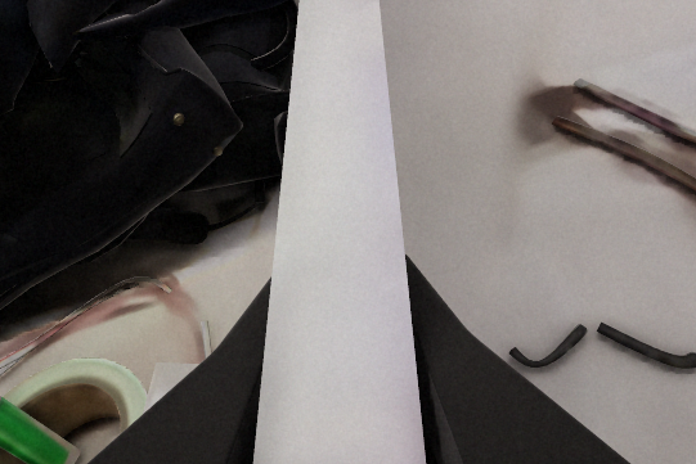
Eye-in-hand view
<question>What's the left-right, up-down, front-back correction to get the jaws on the thin pinkish strip at (4, 364)? Answer in a sentence.</question>
<answer>I can touch the thin pinkish strip at (4, 364) with my fingertips by moving 254 mm to the left, 269 mm down and 208 mm forward.</answer>
<question>Horizontal and vertical move so the jaws point at the green lighter at (26, 440)? Answer in a sentence.</question>
<answer>Lining the jaws up with the green lighter at (26, 440) requires a translation of 193 mm to the left and 240 mm down.</answer>
<question>How far ahead of the fingertips, in the direction they point, is the green lighter at (26, 440)? Answer in a sentence.</question>
<answer>Measured along the approach axis, the fingertips are short of the green lighter at (26, 440) by 128 mm.</answer>
